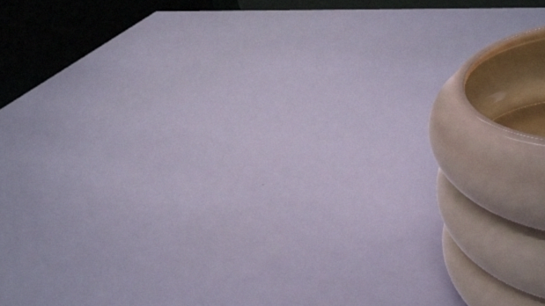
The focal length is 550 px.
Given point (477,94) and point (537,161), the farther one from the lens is point (477,94).
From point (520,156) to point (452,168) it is 1 inch.
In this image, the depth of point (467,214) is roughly 8 inches.
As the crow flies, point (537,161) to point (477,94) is 3 inches.
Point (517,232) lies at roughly 7 inches from the camera.
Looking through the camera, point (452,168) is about 7 inches away.
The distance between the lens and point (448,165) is 7 inches.
